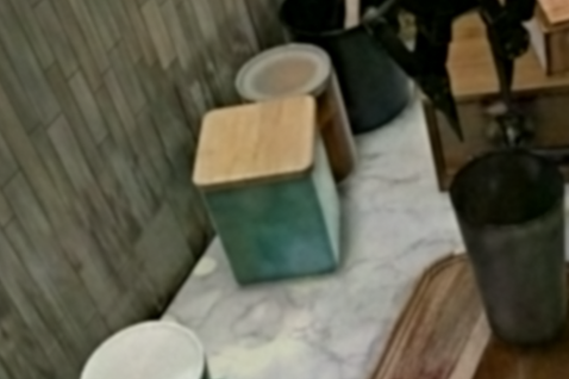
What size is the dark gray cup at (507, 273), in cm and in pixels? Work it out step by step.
Real span: about 17.1 cm
Opposite edges: (506, 150), (509, 344)
Apparent span = sqrt((509 - 506)^2 + (344 - 150)^2) = 194 px
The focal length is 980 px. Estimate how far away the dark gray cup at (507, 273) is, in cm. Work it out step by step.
Depth = focal length * real span / apparent span = 980 * 17.1 / 194 = 86.4 cm
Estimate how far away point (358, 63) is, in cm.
109.8
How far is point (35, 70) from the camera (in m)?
0.815
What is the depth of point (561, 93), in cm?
93.6
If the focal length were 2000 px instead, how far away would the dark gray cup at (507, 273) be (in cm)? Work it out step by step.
Depth = focal length * real span / apparent span = 2000 * 17.1 / 194 = 176.3 cm
